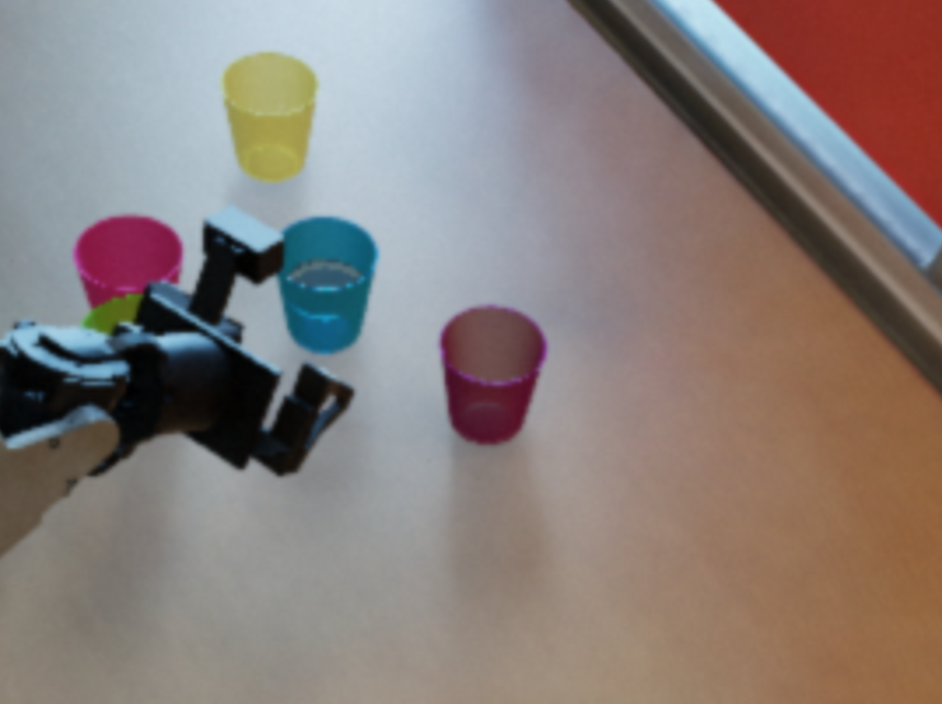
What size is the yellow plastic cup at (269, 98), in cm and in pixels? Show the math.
Physical size ≈ 10.2 cm
Edge pixels: (269, 53), (269, 181)
Apparent size = 181 − 53 = 128 px
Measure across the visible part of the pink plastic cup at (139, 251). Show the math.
Physical size ≈ 7.8 cm
Edge pixels: (77, 270), (181, 240)
Apparent size = √((181 − 77)² + (270 − 240)²) = 108 px
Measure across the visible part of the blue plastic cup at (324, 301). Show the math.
Physical size ≈ 10.2 cm
Edge pixels: (320, 353), (331, 217)
Apparent size = √((331 − 320)² + (353 − 217)²) = 136 px
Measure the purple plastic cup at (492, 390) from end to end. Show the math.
Physical size ≈ 10.2 cm
Edge pixels: (492, 305), (492, 444)
Apparent size = 444 − 305 = 139 px
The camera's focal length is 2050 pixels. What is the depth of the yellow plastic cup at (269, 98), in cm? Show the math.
Distance from the camera = focal length × physical size / apparent size = 2050 × 10.2 / 128 = 163.4 cm
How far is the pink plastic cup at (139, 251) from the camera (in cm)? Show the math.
Distance from the camera = focal length × physical size / apparent size = 2050 × 7.8 / 108 = 148.1 cm
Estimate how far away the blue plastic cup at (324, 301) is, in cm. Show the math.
Distance from the camera = focal length × physical size / apparent size = 2050 × 10.2 / 136 = 153.8 cm
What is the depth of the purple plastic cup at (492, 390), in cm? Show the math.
Distance from the camera = focal length × physical size / apparent size = 2050 × 10.2 / 139 = 150.4 cm
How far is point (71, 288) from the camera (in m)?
1.560
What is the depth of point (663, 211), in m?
1.703
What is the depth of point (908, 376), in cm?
161.6
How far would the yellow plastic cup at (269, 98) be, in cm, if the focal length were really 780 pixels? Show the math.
Distance from the camera = focal length × physical size / apparent size = 780 × 10.2 / 128 = 62.2 cm
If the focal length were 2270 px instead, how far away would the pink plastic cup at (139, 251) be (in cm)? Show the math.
Distance from the camera = focal length × physical size / apparent size = 2270 × 7.8 / 108 = 163.9 cm
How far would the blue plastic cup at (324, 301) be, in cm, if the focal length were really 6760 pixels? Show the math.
Distance from the camera = focal length × physical size / apparent size = 6760 × 10.2 / 136 = 507.0 cm
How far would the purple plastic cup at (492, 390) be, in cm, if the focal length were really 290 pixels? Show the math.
Distance from the camera = focal length × physical size / apparent size = 290 × 10.2 / 139 = 21.3 cm
